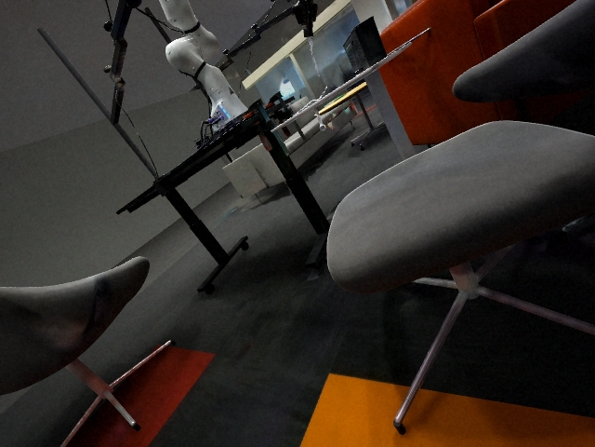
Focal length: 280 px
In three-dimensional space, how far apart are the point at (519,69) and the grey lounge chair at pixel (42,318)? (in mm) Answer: 1560 mm
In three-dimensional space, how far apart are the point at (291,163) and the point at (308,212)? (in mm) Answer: 268 mm
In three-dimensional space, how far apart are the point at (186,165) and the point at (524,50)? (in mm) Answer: 1163 mm
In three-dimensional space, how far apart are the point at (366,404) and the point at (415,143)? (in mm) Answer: 1392 mm
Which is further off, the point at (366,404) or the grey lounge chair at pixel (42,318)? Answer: the grey lounge chair at pixel (42,318)
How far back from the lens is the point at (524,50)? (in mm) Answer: 626 mm
